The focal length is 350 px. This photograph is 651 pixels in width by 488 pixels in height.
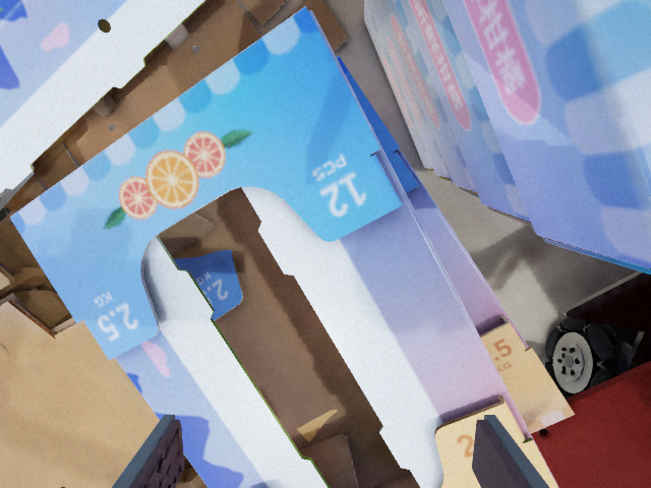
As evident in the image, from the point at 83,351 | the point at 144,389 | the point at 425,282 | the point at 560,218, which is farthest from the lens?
the point at 83,351

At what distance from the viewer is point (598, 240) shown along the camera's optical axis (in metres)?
0.147

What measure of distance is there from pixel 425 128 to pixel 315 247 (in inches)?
10.10

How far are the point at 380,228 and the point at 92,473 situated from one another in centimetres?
69.0

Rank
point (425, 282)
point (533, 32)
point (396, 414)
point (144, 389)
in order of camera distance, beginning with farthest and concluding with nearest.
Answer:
point (144, 389), point (396, 414), point (425, 282), point (533, 32)

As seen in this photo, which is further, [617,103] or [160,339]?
[160,339]

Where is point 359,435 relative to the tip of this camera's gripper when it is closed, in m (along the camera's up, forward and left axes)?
(-0.134, 0.246, -0.034)

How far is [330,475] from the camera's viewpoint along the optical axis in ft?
1.129

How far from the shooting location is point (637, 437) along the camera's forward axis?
34.9 centimetres

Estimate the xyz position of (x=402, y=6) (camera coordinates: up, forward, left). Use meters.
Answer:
(0.186, 0.271, -0.060)

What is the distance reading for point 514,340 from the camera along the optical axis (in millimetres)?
309

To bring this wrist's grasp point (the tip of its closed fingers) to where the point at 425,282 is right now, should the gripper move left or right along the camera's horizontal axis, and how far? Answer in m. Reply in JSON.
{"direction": "right", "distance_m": 0.064}

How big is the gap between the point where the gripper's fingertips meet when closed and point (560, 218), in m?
0.148

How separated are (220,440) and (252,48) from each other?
28.3cm

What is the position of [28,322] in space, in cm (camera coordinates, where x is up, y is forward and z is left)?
(-11.6, 50.9, 43.7)

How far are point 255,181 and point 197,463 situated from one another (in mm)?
236

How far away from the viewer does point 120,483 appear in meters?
0.088

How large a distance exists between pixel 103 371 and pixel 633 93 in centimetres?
64.7

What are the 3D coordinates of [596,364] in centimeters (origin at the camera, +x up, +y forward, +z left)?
(-16.9, 48.3, -37.9)

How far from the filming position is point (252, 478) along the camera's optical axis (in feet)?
0.915

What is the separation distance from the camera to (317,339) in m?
0.340

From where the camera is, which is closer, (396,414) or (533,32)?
(533,32)

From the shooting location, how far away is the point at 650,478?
0.357 metres

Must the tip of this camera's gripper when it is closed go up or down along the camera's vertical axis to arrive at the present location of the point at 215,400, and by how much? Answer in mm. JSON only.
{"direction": "down", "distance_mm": 54}

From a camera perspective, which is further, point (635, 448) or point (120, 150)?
point (635, 448)

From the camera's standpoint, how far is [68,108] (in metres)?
0.344

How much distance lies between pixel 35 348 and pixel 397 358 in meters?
0.575
